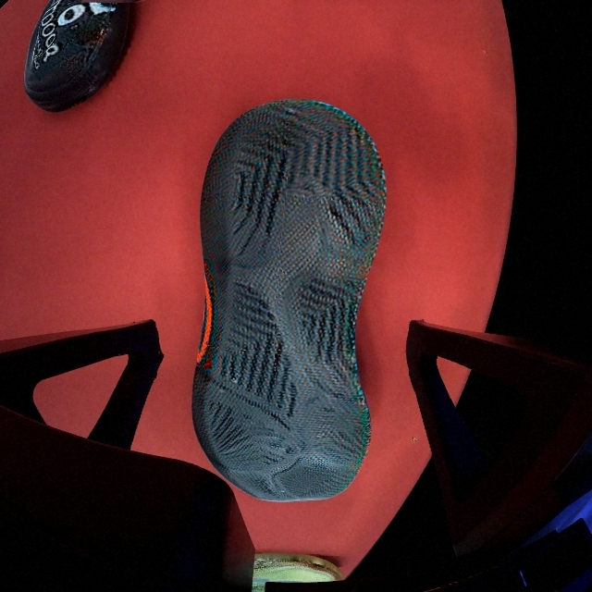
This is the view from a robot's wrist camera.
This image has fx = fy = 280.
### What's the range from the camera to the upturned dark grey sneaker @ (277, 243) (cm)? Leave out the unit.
12.7

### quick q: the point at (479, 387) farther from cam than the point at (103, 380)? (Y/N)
Y.

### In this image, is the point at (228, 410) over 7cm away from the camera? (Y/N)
Y.

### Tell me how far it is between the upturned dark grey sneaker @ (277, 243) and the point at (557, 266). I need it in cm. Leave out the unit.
18.6

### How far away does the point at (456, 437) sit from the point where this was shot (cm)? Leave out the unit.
6.6

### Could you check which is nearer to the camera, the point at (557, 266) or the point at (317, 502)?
point at (557, 266)

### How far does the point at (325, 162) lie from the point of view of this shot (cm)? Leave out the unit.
11.9

